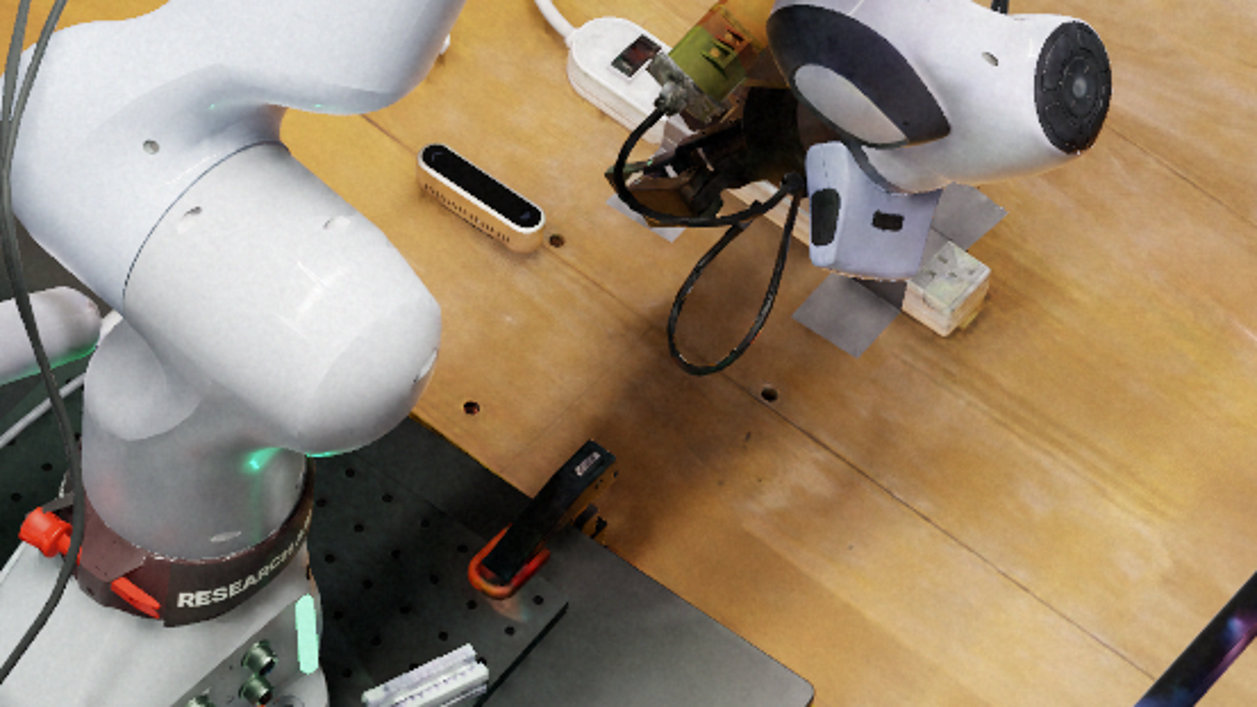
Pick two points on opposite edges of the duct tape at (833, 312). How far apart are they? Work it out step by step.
Real size: about 4.8 cm
Edge pixels: (826, 277), (883, 330)
Size in the image = sqrt((883 - 826)^2 + (330 - 277)^2) = 78 px
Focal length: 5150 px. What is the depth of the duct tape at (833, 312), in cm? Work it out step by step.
Distance from the camera = focal length * real size / size in the image = 5150 * 4.8 / 78 = 316.9 cm
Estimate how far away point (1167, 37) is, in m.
3.153
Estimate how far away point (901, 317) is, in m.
3.002
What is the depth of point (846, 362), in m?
2.977
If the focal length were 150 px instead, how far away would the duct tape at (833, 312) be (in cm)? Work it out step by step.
Distance from the camera = focal length * real size / size in the image = 150 * 4.8 / 78 = 9.2 cm
